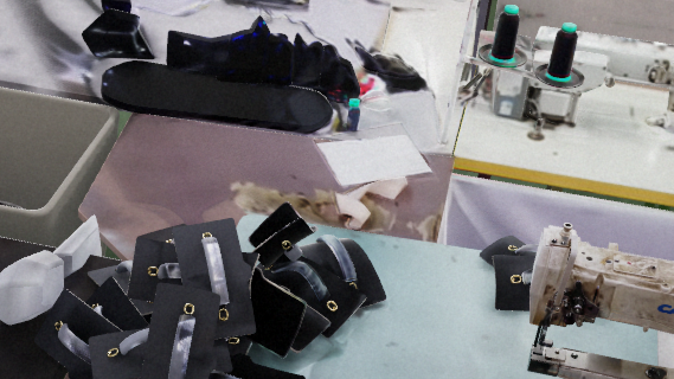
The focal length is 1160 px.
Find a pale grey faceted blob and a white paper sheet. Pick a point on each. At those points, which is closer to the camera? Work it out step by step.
Pale grey faceted blob: pixel (32, 290), depth ≈ 218.7 cm
White paper sheet: pixel (342, 160), depth ≈ 283.5 cm
Compare the depths: 218.7 < 283.5
Closer: pale grey faceted blob
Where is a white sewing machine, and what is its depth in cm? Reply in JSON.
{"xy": [602, 293], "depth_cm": 193.6}
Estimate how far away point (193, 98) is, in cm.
299.5
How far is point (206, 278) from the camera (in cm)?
218.0
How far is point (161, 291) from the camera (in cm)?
208.7
